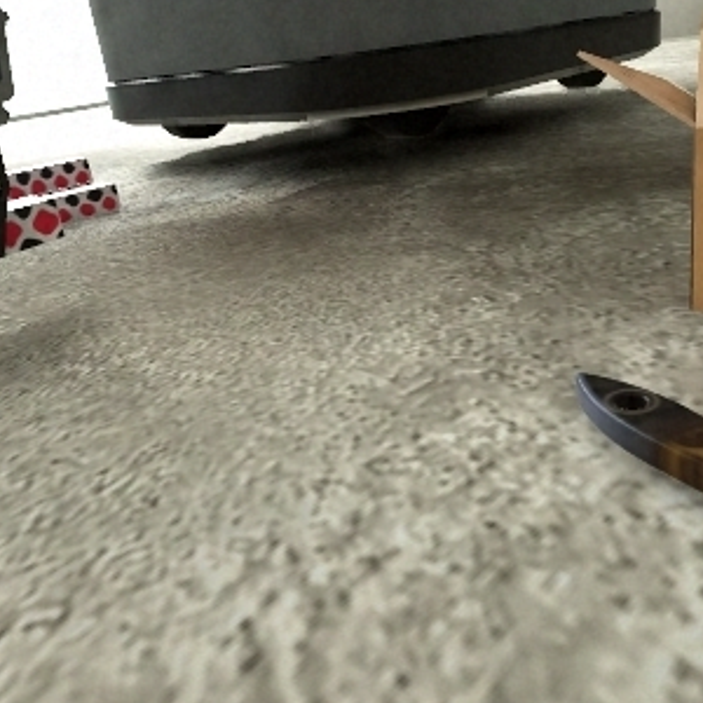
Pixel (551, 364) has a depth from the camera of 25.5 centimeters.
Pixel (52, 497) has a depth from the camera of 22.6 centimeters.
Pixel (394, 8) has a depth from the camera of 57.1 centimeters.
